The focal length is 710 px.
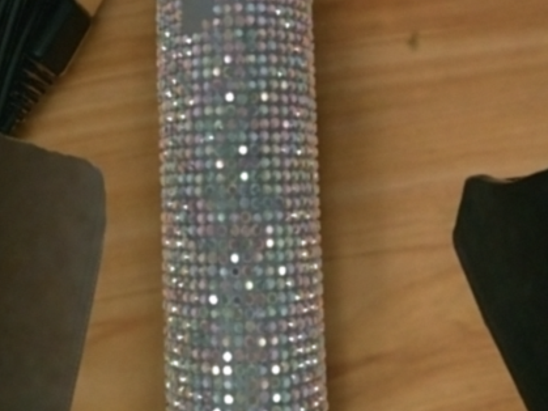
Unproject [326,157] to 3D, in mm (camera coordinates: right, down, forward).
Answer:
(14, -13, 190)

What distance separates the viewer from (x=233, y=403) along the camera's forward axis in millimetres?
149

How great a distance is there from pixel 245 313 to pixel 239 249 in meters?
0.013

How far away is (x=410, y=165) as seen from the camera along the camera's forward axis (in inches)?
7.56

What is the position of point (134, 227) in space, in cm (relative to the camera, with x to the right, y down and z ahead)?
(-3.7, 0.5, 18.4)

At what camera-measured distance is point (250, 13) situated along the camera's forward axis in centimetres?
14.8

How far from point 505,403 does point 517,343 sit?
10.5 cm

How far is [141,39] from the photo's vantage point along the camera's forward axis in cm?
18.5

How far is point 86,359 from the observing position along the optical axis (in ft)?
0.596

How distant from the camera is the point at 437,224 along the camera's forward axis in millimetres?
192

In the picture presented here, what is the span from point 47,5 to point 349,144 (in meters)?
0.089

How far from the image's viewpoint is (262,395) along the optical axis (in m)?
0.149

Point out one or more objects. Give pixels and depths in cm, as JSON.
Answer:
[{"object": "black coiled charging cord", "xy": [55, 24], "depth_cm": 16.8}, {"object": "glittery silver microphone", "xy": [243, 162], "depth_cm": 14.8}]

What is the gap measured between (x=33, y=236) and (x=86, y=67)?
0.127 meters

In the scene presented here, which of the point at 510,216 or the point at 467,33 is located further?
the point at 467,33

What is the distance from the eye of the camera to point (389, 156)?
19.2 centimetres
